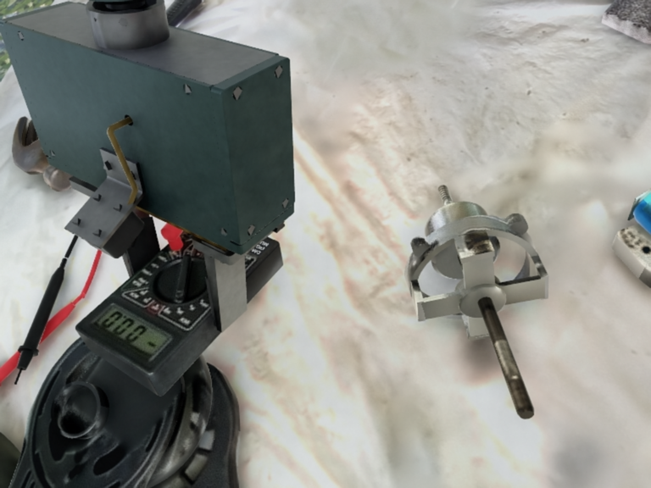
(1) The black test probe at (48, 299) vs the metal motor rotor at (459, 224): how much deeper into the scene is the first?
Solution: 5.3 inches
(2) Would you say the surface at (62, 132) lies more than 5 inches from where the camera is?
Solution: Yes
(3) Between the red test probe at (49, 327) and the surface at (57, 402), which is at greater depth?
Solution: The red test probe at (49, 327)
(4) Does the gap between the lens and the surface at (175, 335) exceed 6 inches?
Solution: Yes
